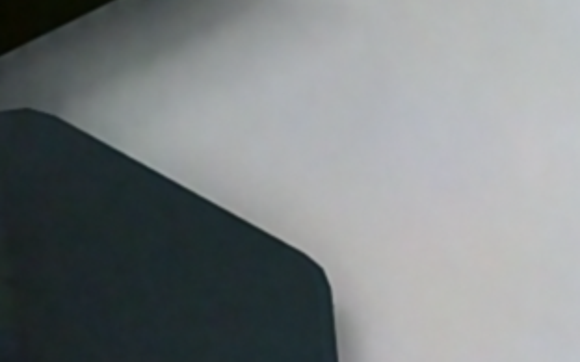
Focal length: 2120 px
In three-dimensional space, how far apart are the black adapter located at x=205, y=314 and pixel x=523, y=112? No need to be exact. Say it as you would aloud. Four inches
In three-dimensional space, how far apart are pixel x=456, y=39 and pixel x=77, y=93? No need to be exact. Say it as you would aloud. Three inches
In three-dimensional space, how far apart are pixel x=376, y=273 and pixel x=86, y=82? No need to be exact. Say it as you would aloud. Three inches
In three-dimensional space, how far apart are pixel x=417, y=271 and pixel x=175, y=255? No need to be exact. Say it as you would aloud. Two inches
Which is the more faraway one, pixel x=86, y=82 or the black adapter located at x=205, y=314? Pixel x=86, y=82
